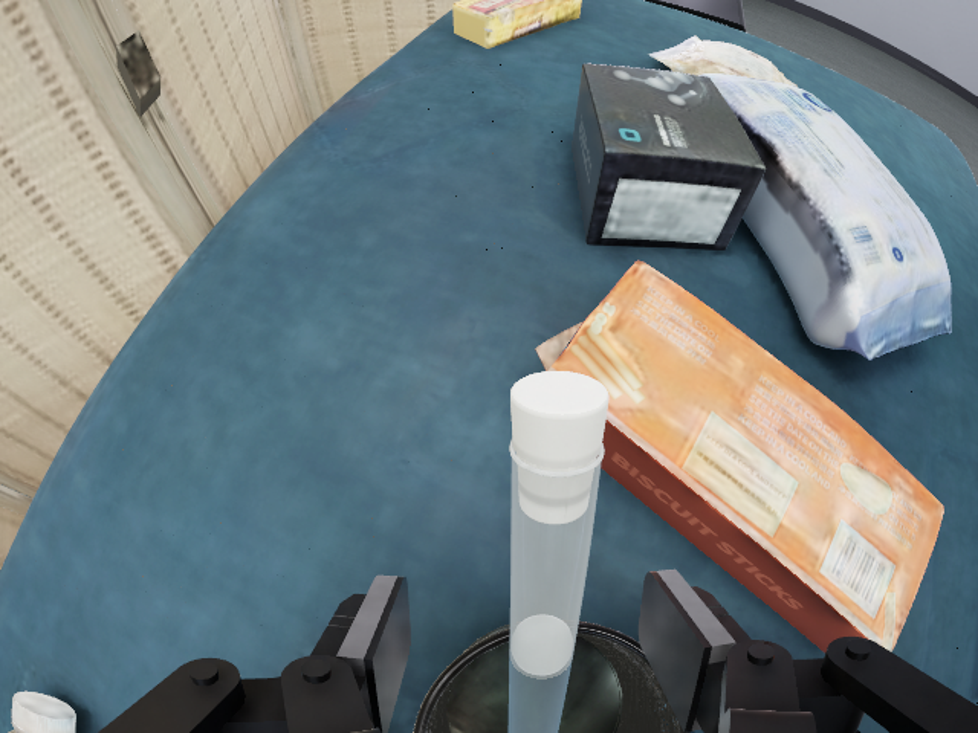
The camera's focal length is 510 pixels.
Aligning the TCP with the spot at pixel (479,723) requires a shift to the left.
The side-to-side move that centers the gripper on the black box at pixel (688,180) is 108 mm right.
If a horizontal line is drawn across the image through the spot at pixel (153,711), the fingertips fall above it.
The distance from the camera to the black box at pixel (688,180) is 267 mm.
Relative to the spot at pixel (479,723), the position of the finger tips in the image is higher.
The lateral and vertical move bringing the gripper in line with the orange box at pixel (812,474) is 140 mm right and 5 mm up.
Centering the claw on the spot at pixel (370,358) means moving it 77 mm left and 55 mm up.
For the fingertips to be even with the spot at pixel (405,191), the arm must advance 246 mm.
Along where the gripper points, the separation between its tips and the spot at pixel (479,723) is 76 mm.
